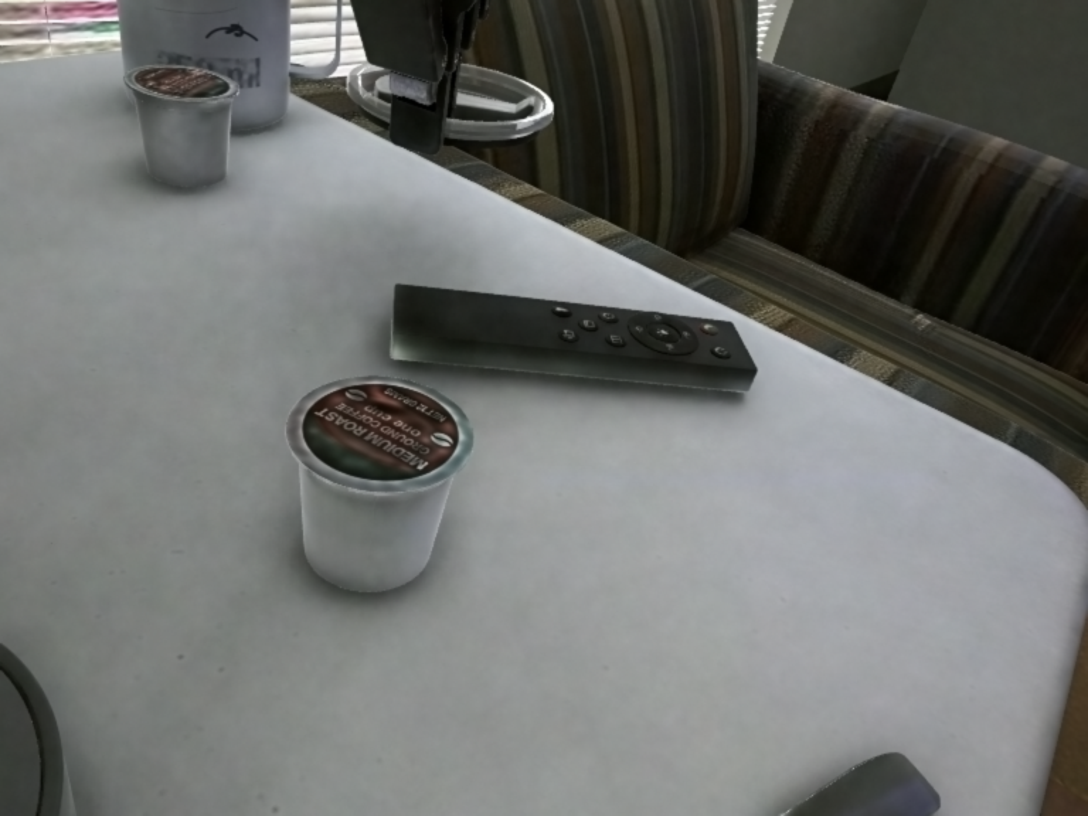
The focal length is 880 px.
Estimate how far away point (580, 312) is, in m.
0.371
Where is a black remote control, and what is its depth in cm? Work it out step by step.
Pixel: (706, 357)
Endpoints: (391, 320), (752, 357)
Size in the image = √((752 - 391)² + (357 - 320)²) = 363 px
Actual size ≈ 15.0 cm
Depth = focal length · actual size / size in the image = 880 · 15.0 / 363 = 36.4 cm
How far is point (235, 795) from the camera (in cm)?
19.7
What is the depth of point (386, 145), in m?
0.518
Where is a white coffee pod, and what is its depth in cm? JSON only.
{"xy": [191, 101], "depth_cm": 39.6}
